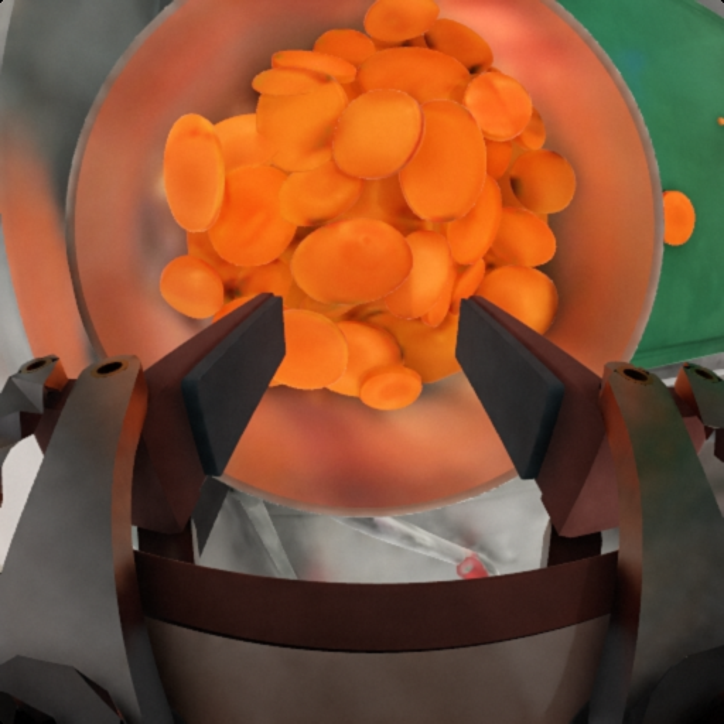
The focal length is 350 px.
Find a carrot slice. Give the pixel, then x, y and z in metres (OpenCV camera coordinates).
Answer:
[357,267], at (-0.002, -0.034, 0.125)

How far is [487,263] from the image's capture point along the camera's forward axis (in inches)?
6.20

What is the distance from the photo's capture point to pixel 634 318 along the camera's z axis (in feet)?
0.354

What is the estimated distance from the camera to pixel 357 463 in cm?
15.9

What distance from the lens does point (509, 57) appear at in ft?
0.320

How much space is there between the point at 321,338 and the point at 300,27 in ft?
0.465

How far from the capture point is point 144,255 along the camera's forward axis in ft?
0.452

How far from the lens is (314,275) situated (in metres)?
0.127

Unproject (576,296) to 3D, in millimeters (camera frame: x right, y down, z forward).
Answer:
(98, -30, 138)

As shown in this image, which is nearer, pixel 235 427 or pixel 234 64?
pixel 235 427

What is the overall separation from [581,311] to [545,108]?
3.66 inches

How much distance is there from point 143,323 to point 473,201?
0.146m

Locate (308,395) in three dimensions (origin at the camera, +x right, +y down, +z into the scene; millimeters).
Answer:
(-29, 18, 191)

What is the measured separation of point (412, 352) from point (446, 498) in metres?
0.070

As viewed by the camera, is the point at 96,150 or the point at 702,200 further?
the point at 702,200

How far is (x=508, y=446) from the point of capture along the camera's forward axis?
0.210 feet

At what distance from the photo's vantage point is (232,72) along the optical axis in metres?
0.115

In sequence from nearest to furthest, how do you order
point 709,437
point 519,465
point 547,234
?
point 709,437
point 519,465
point 547,234
